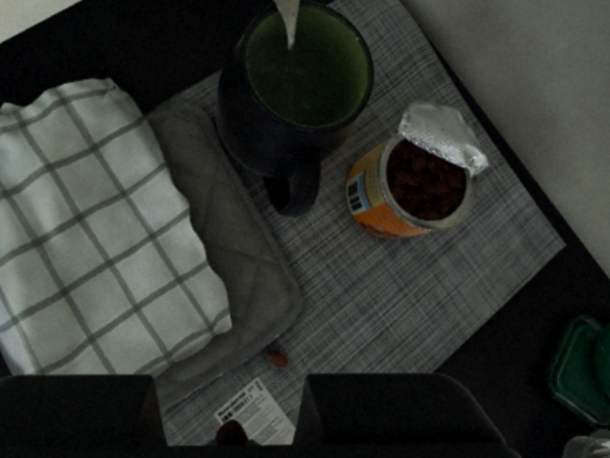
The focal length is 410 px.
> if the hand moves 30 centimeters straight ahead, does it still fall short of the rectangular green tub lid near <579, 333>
no
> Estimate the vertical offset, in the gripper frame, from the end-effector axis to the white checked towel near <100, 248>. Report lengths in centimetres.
up by 1.0 centimeters
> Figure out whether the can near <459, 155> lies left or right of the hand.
right
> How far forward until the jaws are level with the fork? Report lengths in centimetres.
18.3 centimeters
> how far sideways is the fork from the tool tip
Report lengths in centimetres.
right by 3.7 centimeters
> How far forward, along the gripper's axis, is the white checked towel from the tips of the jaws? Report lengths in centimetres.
16.4 centimeters
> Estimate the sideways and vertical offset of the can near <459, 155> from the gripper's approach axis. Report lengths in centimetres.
right by 17.7 centimeters, then up by 6.8 centimeters
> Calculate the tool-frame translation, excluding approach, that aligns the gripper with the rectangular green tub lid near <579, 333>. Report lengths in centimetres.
right by 33.3 centimeters, then down by 10.5 centimeters
